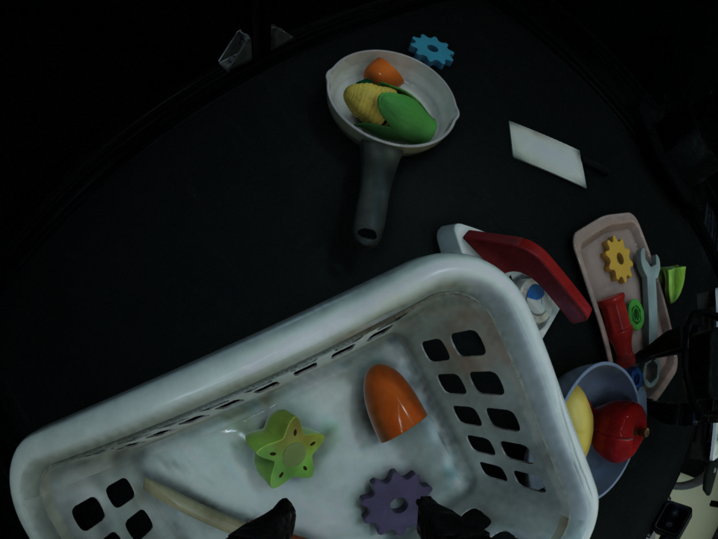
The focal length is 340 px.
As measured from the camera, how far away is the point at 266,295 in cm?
23.4

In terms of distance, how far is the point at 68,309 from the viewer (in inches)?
7.84

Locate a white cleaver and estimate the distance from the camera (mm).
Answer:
(570, 161), 324 mm

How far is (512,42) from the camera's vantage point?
37.8cm

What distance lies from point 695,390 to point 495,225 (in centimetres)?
21.5

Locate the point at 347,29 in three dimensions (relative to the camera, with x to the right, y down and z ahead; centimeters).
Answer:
(-1.3, -26.7, 31.2)

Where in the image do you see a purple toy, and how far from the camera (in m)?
(383, 523), 0.191 m

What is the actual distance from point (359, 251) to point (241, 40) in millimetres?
218

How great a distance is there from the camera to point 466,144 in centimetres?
30.3

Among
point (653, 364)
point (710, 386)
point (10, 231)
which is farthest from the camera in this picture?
point (653, 364)

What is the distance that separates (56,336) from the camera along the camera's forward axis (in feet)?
0.628

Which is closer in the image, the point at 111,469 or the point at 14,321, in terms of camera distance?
the point at 111,469

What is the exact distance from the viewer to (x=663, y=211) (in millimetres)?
361

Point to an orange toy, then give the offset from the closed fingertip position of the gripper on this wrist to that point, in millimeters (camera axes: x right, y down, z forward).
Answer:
(381, 402), offset (15, -3, 95)

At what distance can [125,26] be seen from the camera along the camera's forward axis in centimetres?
15.3

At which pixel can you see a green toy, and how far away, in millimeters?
(294, 456), 177 millimeters

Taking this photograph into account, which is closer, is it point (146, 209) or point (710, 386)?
point (710, 386)

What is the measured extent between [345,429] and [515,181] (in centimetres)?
27.1

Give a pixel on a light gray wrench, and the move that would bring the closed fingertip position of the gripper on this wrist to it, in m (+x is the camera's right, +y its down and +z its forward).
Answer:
(650,327), offset (0.330, -0.018, 0.180)

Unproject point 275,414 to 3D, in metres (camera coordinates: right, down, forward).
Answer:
(-0.051, 0.089, 0.191)

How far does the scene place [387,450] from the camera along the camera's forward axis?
215 millimetres

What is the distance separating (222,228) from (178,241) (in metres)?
0.036
